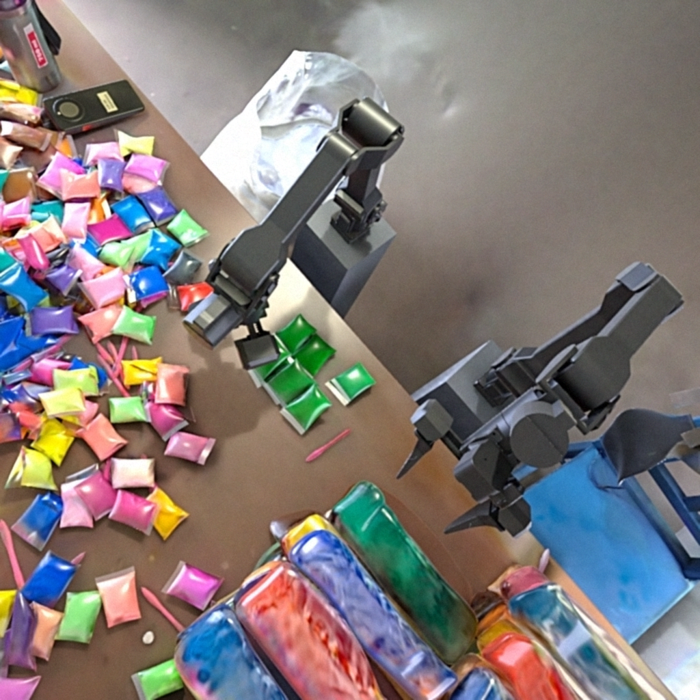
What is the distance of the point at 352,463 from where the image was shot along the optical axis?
102.9cm

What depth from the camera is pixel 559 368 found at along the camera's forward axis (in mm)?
650

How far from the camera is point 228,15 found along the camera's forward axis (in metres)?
2.050

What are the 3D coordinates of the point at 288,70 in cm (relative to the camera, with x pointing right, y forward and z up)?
(-14.1, 132.2, 63.9)

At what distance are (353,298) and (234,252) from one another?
76.8 cm

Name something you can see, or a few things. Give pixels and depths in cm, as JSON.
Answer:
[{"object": "small purple bag", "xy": [160, 214], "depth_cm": 106.5}, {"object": "small green bag", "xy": [349, 389], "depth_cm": 104.2}, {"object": "small magenta bag", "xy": [100, 230], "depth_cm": 102.7}]

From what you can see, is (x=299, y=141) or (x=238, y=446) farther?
(x=299, y=141)

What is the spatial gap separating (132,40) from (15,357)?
1.458 meters

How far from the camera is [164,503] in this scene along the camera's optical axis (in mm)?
924

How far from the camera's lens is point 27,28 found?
982 mm

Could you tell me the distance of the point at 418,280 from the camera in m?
1.893

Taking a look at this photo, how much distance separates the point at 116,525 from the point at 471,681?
576 millimetres

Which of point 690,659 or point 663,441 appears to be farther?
point 690,659

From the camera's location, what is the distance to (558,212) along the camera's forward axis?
6.872 feet

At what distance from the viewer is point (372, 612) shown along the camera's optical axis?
0.770 metres

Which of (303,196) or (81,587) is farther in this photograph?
(81,587)

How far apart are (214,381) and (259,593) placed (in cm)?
39.2

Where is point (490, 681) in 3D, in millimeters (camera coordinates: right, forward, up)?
(189, 780, -447)
